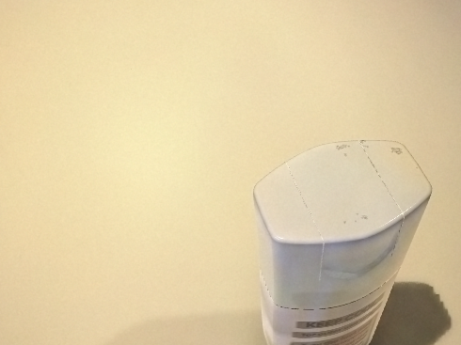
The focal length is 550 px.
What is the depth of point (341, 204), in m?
0.145
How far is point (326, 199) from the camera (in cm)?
14.6
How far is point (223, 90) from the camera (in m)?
0.337
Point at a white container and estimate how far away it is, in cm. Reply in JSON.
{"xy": [285, 334], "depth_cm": 19.2}
